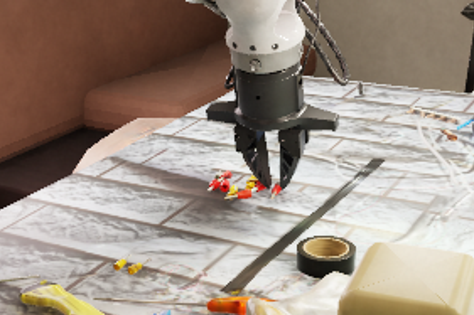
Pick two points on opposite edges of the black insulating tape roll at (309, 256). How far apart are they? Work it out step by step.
True size ≈ 5.4 cm
Opposite edges: (297, 257), (355, 257)
Size in pixels = 355 − 297 = 58 px
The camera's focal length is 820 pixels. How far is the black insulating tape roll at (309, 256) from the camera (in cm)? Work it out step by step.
Distance from the camera = focal length × true size / size in pixels = 820 × 5.4 / 58 = 76.3 cm
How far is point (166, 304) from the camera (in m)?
0.743
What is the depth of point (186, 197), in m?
0.978
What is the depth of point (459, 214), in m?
0.900
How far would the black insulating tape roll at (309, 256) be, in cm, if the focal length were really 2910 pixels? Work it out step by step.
Distance from the camera = focal length × true size / size in pixels = 2910 × 5.4 / 58 = 270.9 cm
